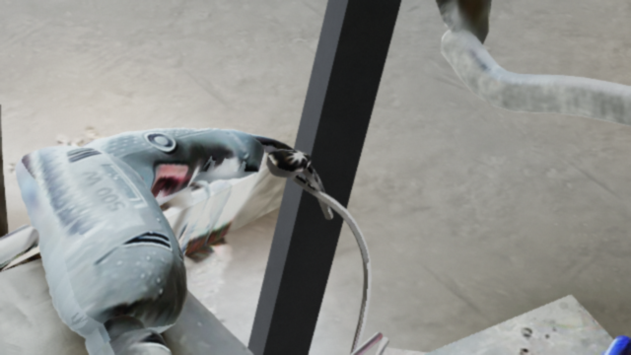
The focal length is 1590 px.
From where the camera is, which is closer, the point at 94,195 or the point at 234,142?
the point at 94,195

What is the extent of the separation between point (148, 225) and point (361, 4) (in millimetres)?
321

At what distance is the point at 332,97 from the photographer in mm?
1248

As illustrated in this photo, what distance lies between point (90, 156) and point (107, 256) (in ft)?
0.325

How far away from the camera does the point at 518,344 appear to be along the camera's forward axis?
46.28 inches

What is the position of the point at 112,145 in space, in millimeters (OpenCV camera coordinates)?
(-132, -21, 1038)

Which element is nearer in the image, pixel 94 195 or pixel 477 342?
pixel 94 195

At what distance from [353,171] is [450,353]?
20.9cm

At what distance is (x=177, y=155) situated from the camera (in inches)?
41.57

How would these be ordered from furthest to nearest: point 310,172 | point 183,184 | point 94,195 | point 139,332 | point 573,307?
point 573,307, point 310,172, point 183,184, point 94,195, point 139,332

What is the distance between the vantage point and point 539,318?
1.201 metres

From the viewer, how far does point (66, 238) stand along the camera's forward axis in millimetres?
948

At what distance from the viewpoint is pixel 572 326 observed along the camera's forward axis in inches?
47.33

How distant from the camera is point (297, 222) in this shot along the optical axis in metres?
1.321

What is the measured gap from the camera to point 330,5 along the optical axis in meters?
1.235

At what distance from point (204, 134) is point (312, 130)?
20.3cm

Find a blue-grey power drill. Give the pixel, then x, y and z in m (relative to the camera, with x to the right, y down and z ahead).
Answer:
(114,238), at (-0.118, 0.036, 0.940)

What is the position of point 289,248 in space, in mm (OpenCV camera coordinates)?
(-22, 59, 1337)
